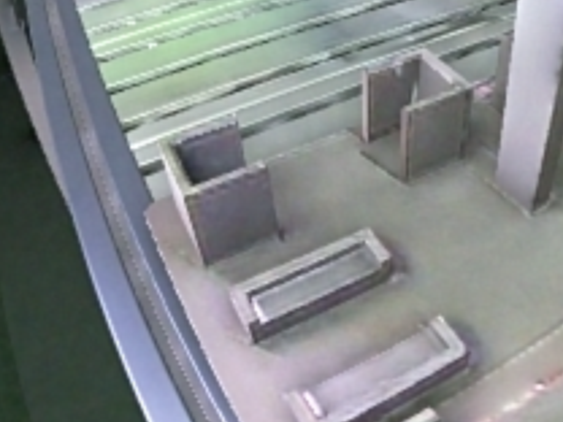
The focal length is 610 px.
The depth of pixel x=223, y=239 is 9.5 inches.
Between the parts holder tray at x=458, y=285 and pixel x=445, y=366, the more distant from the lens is the parts holder tray at x=458, y=285.
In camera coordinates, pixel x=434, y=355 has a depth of 7.7 inches.
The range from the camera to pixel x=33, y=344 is 48.5 inches.
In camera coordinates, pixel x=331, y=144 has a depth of 11.4 inches.
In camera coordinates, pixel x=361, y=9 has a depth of 15.8 inches.
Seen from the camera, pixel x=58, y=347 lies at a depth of 48.2 inches.
